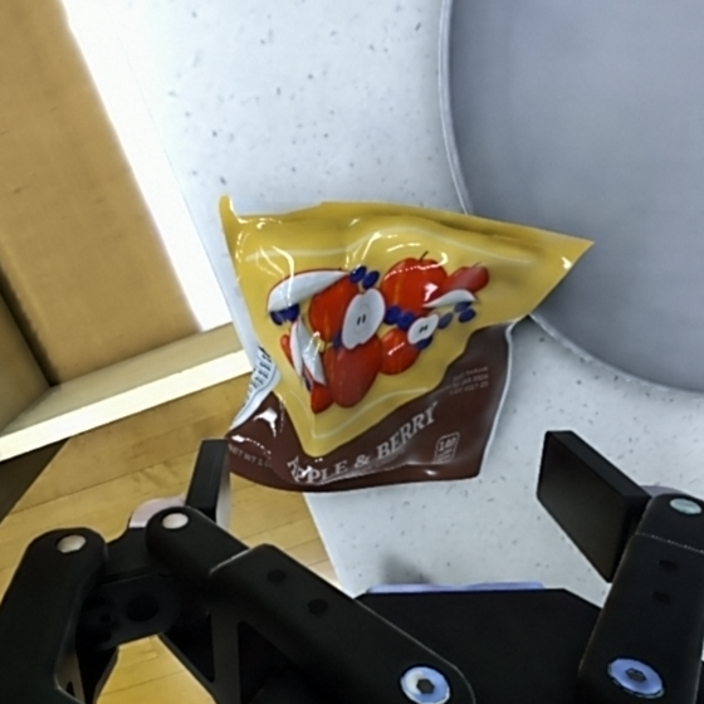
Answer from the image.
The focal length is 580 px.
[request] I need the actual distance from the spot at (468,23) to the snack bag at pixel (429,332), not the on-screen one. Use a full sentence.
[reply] Measured in 3D, the distance from the spot at (468,23) to the snack bag at pixel (429,332) is 10.5 centimetres.
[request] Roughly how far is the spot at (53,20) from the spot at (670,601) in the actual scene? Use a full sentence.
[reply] distance from the spot at (53,20) to the spot at (670,601) is roughly 39.7 centimetres
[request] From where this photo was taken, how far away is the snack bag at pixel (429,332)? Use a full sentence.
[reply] The z-distance from the camera to the snack bag at pixel (429,332) is 21.1 centimetres.
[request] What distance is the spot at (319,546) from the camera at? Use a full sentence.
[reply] The spot at (319,546) lies at roughly 125.3 centimetres from the camera.
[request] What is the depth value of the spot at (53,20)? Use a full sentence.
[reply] Measured from the camera, the spot at (53,20) is 32.8 centimetres away.
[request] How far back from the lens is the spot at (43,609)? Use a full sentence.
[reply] From the lens, the spot at (43,609) is about 8.0 centimetres away.
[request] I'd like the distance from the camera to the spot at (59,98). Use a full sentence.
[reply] From the viewpoint of this photo, the spot at (59,98) is 33.8 centimetres away.
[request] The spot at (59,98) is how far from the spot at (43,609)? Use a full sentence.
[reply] The segment joining the spot at (43,609) and the spot at (59,98) has a length of 34.6 centimetres.
